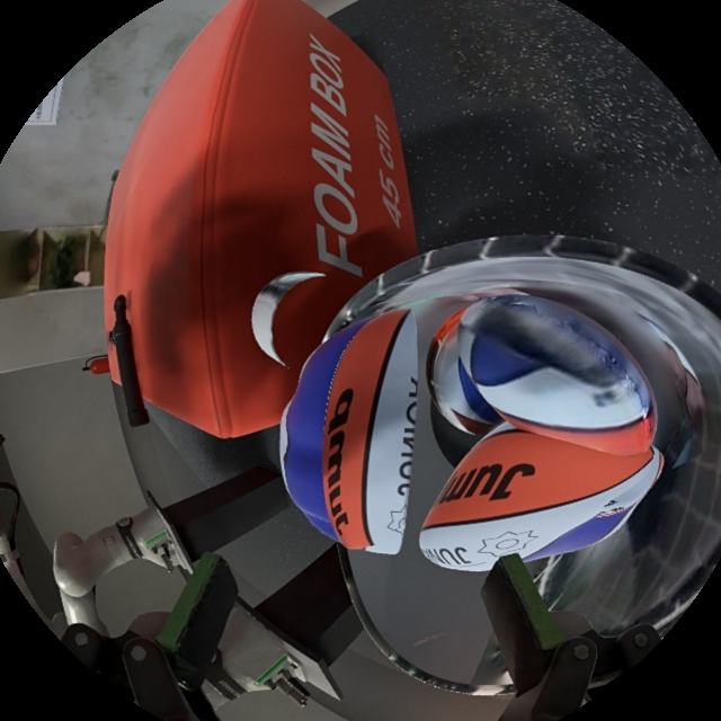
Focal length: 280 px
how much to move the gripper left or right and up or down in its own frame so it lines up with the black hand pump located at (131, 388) 345 millimeters to the left, then 18 millimeters down.
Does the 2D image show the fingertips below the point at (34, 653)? No.
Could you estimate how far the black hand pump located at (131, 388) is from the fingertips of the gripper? 424 millimeters.
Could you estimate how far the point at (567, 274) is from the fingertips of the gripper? 188 millimeters.
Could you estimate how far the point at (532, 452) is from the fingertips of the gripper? 135 millimeters.
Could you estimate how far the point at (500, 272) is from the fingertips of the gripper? 179 millimeters.
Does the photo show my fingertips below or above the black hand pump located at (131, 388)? Below.
